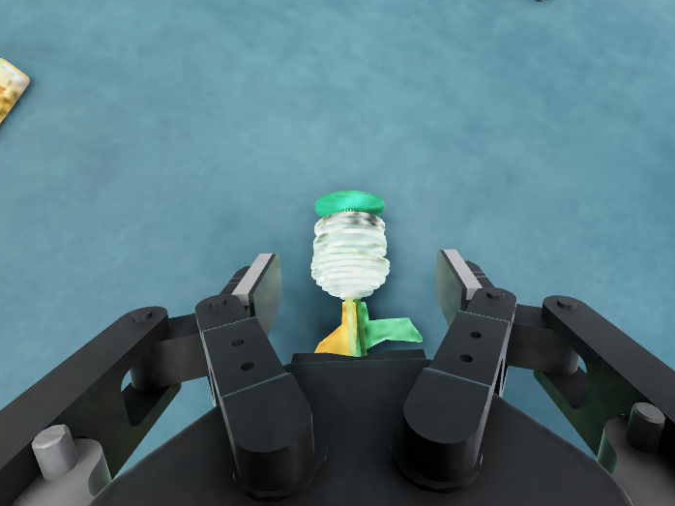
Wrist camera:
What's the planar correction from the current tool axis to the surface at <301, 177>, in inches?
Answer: left by 1.4 inches and up by 1.0 inches
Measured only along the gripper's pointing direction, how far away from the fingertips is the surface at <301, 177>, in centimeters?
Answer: 8.8 centimeters
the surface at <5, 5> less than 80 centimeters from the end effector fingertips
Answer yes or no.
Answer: yes
